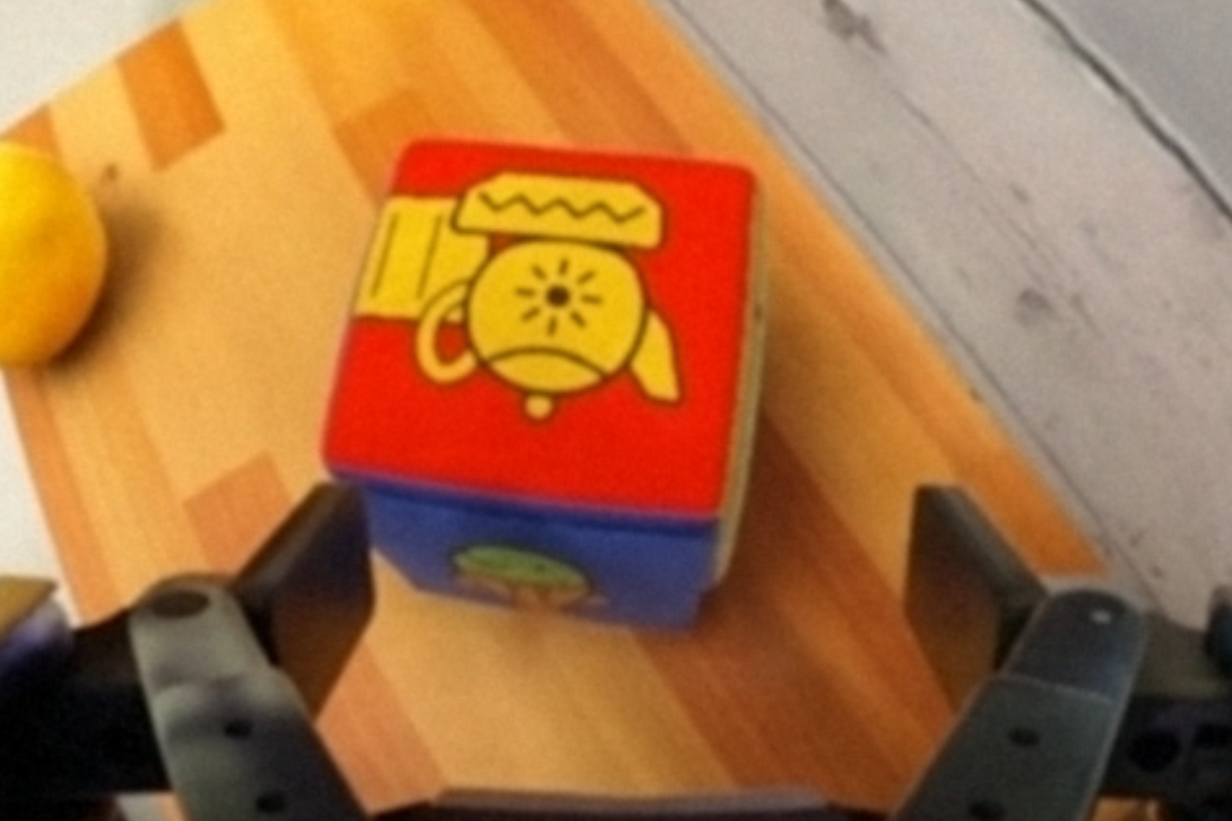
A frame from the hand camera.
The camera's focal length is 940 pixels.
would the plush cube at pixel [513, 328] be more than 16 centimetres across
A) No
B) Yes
A)
